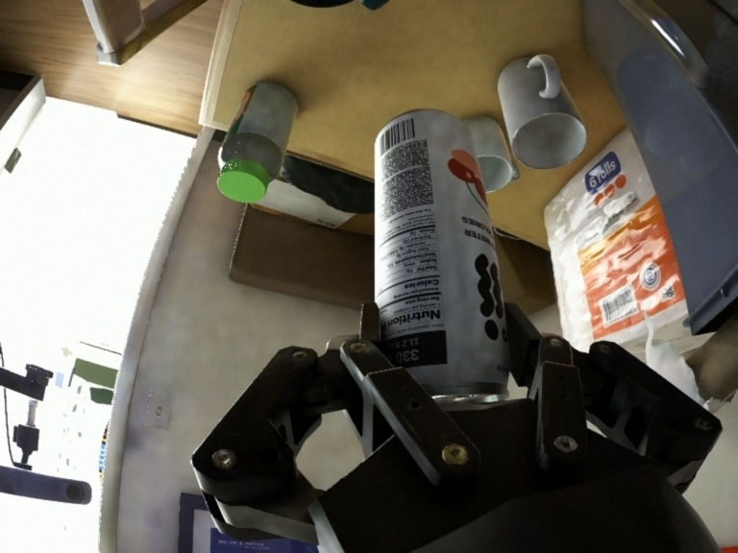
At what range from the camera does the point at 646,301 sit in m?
0.397

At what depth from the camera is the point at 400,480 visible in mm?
71

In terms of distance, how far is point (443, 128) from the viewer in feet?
0.580

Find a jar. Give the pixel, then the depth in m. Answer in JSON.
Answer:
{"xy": [269, 110], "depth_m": 0.418}

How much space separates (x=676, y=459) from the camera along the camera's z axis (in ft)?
0.224

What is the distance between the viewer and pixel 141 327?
1003 mm

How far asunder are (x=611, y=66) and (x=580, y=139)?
0.095m

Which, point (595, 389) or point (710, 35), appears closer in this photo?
point (595, 389)

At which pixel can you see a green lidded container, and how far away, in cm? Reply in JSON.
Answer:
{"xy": [256, 179], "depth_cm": 39.3}

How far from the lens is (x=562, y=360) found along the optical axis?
0.108 metres

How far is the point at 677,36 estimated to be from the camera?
0.263 ft

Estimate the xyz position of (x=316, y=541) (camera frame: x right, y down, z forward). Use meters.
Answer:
(-0.011, 0.058, 0.068)

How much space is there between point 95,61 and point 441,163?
1677mm

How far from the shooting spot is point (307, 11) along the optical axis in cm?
35.0

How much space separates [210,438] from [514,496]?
68 mm

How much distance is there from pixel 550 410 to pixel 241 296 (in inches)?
48.18

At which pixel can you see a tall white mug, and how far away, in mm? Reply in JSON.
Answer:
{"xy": [531, 85], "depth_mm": 347}

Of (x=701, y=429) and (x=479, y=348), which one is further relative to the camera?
(x=479, y=348)

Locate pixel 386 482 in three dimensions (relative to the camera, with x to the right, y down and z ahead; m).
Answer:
(0.004, 0.043, 0.071)
